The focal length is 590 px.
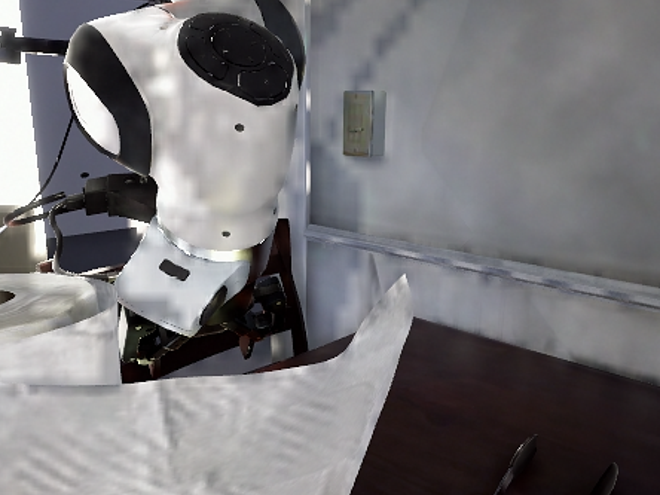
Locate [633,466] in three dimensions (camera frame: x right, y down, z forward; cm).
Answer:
(33.8, 24.3, 63.8)

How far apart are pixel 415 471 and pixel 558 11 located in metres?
0.685

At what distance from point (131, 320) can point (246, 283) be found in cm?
11.4

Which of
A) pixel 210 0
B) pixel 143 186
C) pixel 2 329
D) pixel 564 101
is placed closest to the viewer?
pixel 2 329

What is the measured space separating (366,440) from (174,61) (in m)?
0.232

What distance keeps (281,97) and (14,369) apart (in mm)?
202

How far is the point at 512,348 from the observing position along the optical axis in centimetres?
97.1

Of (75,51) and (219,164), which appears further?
(75,51)

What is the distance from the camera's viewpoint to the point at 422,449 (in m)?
0.670

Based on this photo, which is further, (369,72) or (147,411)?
(369,72)

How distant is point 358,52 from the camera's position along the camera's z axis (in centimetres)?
113.9

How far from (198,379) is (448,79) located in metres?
0.913

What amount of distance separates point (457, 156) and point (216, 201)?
0.724m

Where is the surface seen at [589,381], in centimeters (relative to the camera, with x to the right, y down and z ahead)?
(38.1, 19.6, 84.9)

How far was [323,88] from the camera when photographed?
1215 mm

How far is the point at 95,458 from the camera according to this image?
200mm

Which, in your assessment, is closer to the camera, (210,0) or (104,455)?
(104,455)

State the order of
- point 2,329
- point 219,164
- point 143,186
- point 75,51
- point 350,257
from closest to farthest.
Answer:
point 2,329 < point 219,164 < point 75,51 < point 143,186 < point 350,257

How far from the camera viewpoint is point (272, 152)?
0.362m

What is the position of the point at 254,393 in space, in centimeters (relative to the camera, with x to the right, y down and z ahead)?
(-2.7, 5.3, 21.3)

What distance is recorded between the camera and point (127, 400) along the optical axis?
0.645 feet

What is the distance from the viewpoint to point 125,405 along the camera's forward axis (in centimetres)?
19.7

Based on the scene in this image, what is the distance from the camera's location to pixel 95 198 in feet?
1.587
